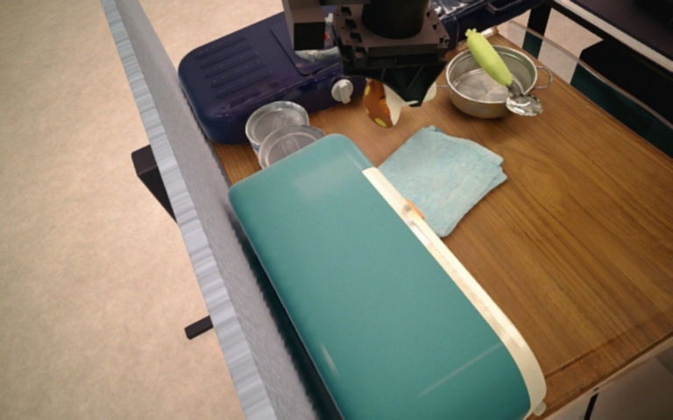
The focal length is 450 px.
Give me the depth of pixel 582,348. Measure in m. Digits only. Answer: 0.36
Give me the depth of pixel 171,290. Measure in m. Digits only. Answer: 1.23
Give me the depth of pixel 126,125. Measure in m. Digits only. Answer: 1.66
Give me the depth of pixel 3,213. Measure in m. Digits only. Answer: 1.50
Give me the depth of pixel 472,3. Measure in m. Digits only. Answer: 0.57
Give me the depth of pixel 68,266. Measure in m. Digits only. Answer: 1.33
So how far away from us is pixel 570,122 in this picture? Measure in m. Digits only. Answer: 0.49
